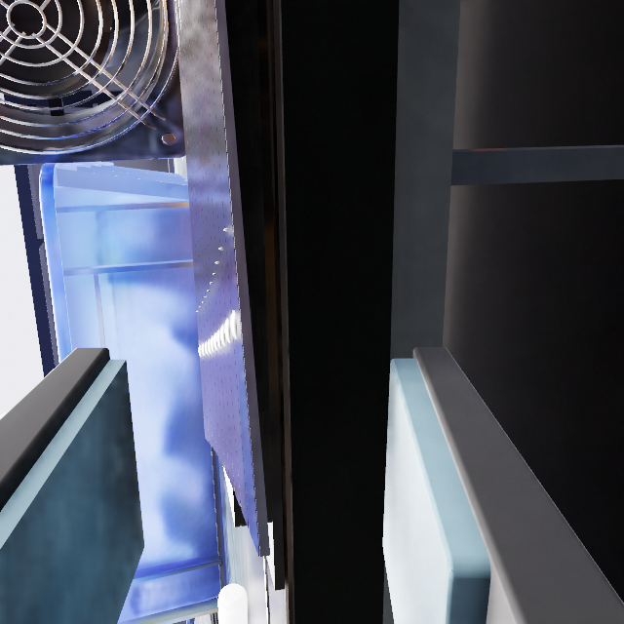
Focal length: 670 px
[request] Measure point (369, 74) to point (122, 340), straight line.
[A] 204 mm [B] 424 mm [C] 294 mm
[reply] C
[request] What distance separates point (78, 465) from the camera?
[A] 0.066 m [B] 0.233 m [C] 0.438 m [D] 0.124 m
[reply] A
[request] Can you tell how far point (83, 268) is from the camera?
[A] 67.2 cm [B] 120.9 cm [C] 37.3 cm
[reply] C
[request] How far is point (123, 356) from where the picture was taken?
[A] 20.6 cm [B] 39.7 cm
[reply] B
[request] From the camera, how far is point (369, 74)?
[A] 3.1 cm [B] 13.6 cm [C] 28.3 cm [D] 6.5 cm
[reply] B
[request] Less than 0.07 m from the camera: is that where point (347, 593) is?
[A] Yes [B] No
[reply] B
